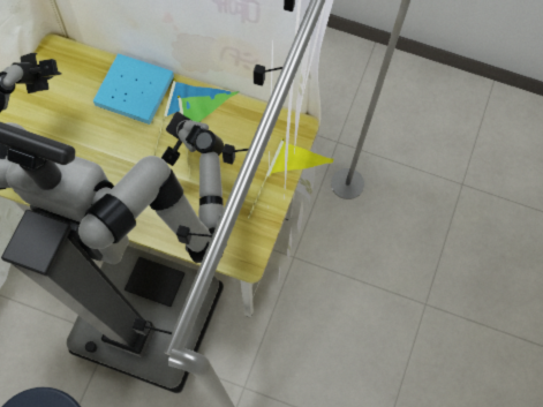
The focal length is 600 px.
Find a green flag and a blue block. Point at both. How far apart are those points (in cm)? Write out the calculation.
Green flag: pixel (195, 112), depth ~ 196.6 cm
Blue block: pixel (123, 85), depth ~ 196.2 cm
Gap in the image plane ~ 24.9 cm
Depth gap = 196.6 - 196.2 = 0.4 cm
Total distance = sqrt(gap in the image plane**2 + depth gap**2) = sqrt(24.9**2 + 0.4**2) = 24.9 cm
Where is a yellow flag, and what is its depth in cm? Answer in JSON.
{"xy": [303, 156], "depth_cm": 192.8}
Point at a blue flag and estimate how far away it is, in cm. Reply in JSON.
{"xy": [179, 89], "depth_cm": 198.8}
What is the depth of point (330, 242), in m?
2.637
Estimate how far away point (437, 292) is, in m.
2.582
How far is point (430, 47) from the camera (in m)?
2.839
